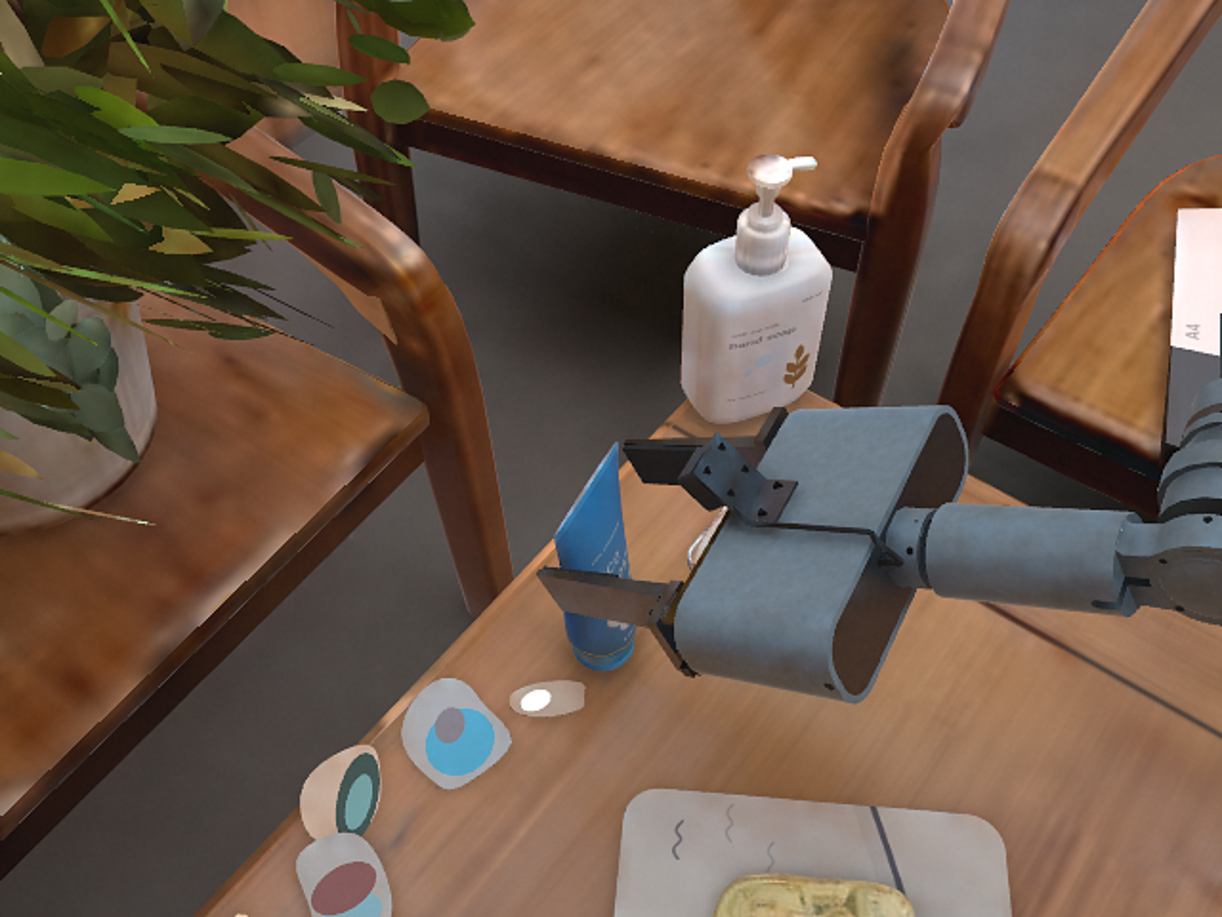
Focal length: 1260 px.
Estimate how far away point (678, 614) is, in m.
0.575
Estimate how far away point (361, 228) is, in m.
1.026
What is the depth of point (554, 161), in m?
1.381
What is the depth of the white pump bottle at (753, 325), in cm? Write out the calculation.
Real size ≈ 9.3 cm
Opposite edges: (683, 325), (822, 325)
Size in the image = 822 − 683 = 139 px
Distance from the camera = focal length × real size ÷ size in the image = 1260 × 9.3 ÷ 139 = 84.3 cm
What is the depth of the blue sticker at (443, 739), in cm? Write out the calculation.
Real size ≈ 5.2 cm
Opposite edges: (416, 764), (483, 705)
Size in the image = √((483 − 416)² + (764 − 705)²) = 89 px
Distance from the camera = focal length × real size ÷ size in the image = 1260 × 5.2 ÷ 89 = 73.6 cm
